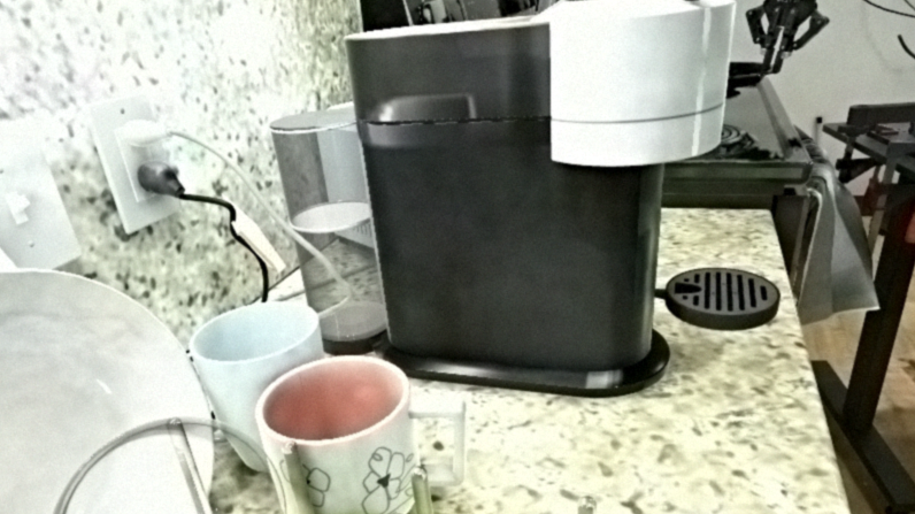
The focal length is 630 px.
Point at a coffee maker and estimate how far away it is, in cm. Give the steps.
Location: (516, 273)
Edges: (513, 389), (540, 12)
Size in pixels = √((540 - 513)² + (389 - 12)²) = 378 px
Physical size ≈ 29.7 cm
Distance from the camera = focal length · physical size / size in pixels = 630 · 29.7 / 378 = 49.5 cm
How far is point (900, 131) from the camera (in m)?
1.425
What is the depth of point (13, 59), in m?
0.486
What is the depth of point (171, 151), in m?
0.644
